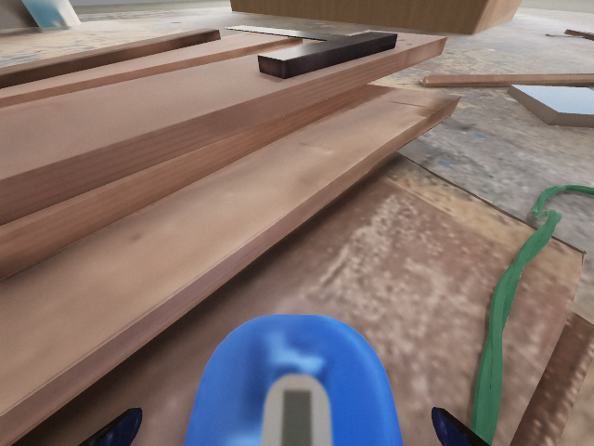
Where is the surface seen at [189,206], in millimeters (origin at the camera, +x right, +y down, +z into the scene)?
(-61, -9, 125)

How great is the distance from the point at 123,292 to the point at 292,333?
0.235 feet

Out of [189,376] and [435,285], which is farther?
[435,285]

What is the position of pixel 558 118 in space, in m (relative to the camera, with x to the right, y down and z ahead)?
(0.372, -0.149, 0.313)

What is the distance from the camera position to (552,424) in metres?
0.09

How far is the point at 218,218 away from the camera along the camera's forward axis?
0.12 m

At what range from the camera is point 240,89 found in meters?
0.16

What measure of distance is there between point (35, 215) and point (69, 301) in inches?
1.77

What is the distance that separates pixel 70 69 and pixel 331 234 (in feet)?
0.92

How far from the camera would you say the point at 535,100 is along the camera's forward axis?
1.133 feet

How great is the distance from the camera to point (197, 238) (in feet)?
0.35

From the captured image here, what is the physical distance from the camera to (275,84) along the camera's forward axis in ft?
0.53

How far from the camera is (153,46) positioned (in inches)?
9.68

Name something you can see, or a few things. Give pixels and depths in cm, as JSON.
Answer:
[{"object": "long brown board", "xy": [142, 255], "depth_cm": 10.3}, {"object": "white square panel", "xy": [543, 99], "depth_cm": 34.3}, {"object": "dark grey try square", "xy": [361, 45], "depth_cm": 19.9}, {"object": "green cord", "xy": [485, 385], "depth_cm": 8.7}, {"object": "brown wooden plank", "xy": [155, 124], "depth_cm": 12.0}, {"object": "thin brown batten", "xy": [517, 78], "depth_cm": 42.5}]

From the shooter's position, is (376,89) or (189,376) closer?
(189,376)

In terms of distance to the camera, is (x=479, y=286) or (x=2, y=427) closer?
(x=2, y=427)

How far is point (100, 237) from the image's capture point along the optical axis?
0.11 m

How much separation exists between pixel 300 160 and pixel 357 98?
0.14 meters
